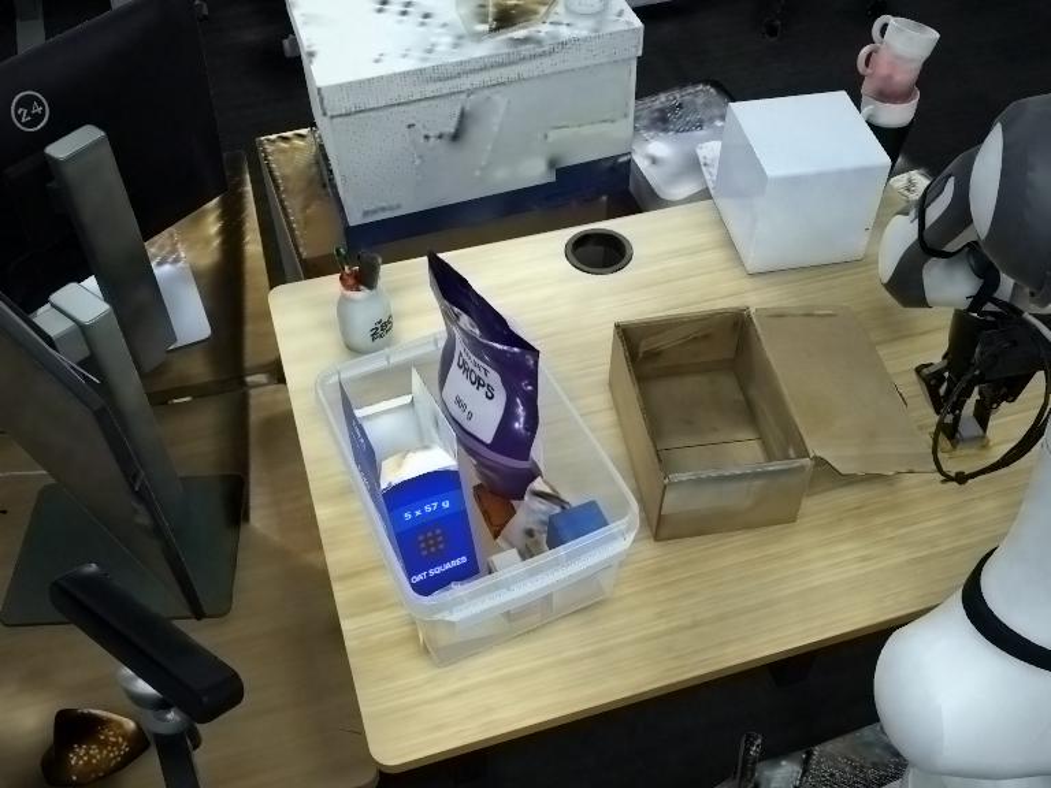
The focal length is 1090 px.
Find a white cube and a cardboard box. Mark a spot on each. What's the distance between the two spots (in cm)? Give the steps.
White cube: at (799, 186), depth ≈ 135.8 cm
Cardboard box: at (715, 413), depth ≈ 129.3 cm
Offset in the image plane ≈ 30.6 cm
Depth offset = 135.8 - 129.3 = 6.5 cm
Total distance = sqrt(offset in the image plane^2 + depth offset^2) = sqrt(30.6^2 + 6.5^2) = 31.3 cm
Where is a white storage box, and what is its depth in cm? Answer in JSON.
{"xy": [366, 153], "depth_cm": 163.9}
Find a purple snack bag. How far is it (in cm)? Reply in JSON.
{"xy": [478, 375], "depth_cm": 109.6}
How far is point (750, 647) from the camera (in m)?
1.094
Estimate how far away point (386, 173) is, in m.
1.675
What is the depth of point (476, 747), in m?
1.042
